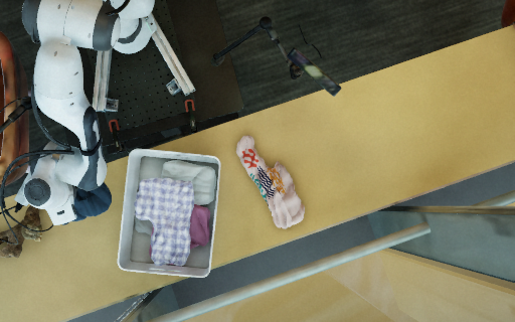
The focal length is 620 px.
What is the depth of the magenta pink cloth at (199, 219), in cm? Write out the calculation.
True span ≈ 12.8 cm
Edge pixels: (198, 245), (200, 206)
Span in pixels = √((200 - 198)² + (245 - 206)²) = 39 px
Depth = focal length · true span / span in pixels = 620 · 12.8 / 39 = 203.5 cm
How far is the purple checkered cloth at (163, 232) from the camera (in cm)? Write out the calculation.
True span ≈ 27.3 cm
Edge pixels: (163, 179), (163, 264)
Span in pixels = 264 - 179 = 85 px
Depth = focal length · true span / span in pixels = 620 · 27.3 / 85 = 199.1 cm
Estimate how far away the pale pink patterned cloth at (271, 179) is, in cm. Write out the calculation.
True span ≈ 33.7 cm
Edge pixels: (247, 136), (296, 224)
Span in pixels = √((296 - 247)² + (224 - 136)²) = 101 px
Depth = focal length · true span / span in pixels = 620 · 33.7 / 101 = 206.9 cm
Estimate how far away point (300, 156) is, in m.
2.108
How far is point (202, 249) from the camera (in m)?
2.071
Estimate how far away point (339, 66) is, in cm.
289.9
